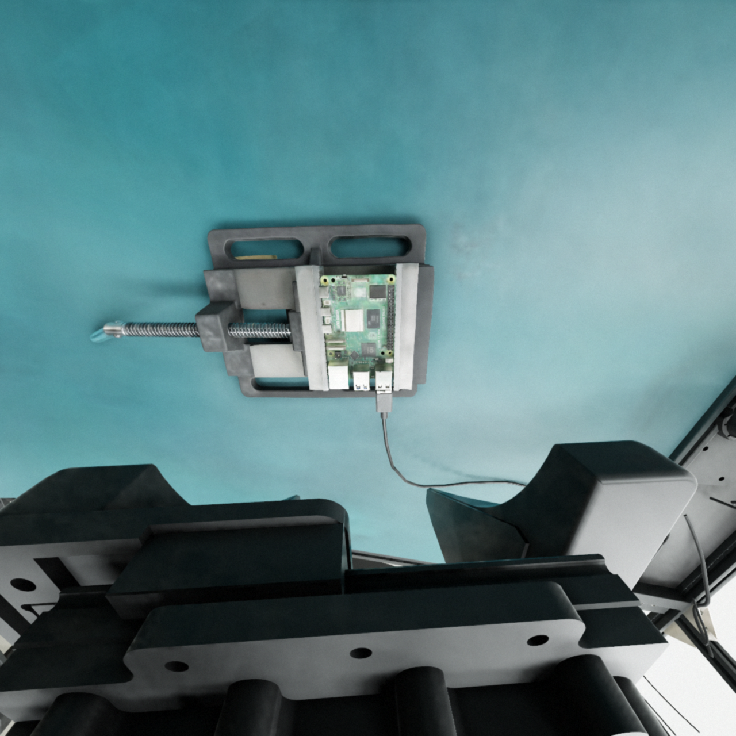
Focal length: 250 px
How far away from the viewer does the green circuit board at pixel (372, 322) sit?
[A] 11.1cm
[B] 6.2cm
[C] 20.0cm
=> [C]
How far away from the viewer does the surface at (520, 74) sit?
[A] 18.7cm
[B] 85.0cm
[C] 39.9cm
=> [A]
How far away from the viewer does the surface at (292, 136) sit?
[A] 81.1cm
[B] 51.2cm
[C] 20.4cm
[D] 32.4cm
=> [C]
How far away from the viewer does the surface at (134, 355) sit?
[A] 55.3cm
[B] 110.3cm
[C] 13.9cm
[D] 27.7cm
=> [D]
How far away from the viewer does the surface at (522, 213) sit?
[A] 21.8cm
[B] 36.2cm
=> [A]
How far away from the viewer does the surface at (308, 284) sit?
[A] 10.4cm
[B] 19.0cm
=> [B]
